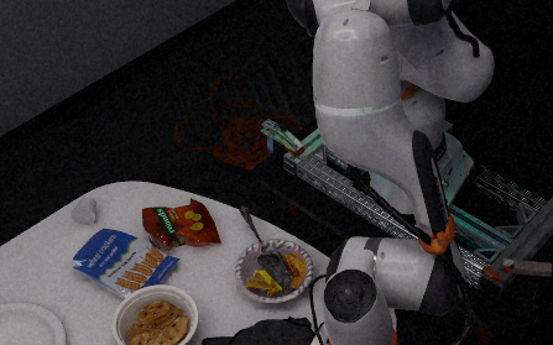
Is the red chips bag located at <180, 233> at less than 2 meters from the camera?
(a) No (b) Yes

b

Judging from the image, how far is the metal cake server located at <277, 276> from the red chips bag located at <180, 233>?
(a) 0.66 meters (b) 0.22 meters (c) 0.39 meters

b

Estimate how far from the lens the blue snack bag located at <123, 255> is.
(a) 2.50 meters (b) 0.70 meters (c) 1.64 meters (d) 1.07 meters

c

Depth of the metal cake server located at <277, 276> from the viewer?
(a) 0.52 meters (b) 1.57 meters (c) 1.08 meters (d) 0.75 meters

b

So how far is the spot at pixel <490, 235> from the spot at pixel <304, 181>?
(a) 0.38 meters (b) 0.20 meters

a

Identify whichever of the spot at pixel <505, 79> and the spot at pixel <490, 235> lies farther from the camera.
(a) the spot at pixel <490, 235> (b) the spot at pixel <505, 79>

b

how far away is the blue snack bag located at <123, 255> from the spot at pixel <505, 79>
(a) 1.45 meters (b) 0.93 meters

b

